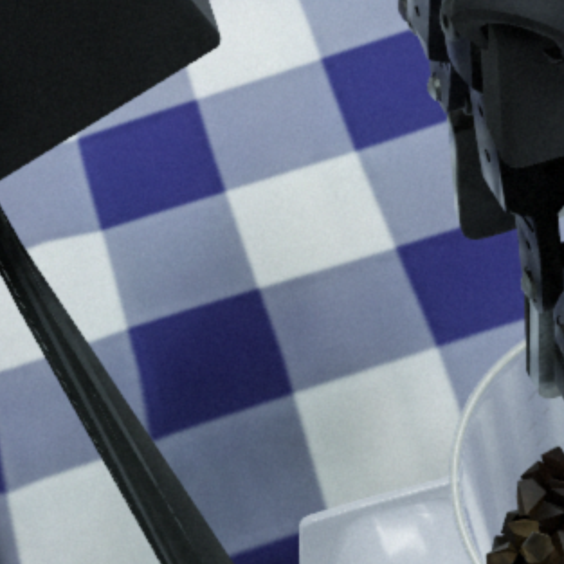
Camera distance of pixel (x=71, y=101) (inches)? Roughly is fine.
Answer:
5
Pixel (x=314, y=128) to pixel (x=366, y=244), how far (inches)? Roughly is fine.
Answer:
2
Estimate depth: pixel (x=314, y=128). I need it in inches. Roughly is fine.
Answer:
19
